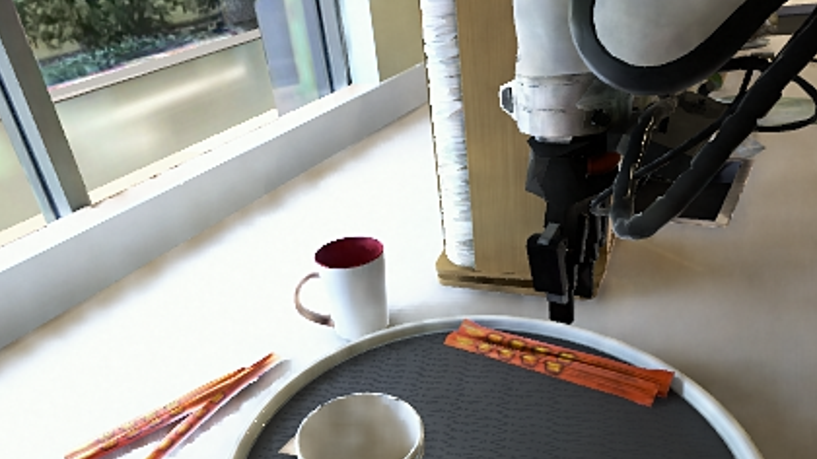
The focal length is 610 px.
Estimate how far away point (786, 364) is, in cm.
61.3
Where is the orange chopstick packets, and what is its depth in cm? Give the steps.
Pixel: (524, 358)
Opposite edges: (445, 340), (655, 396)
Size in the image = √((655 - 445)² + (396 - 340)²) = 217 px
True size ≈ 21.9 cm
Depth = focal length × true size / size in the image = 610 × 21.9 / 217 = 61.6 cm
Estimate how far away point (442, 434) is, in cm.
57.4
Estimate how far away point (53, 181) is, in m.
1.073
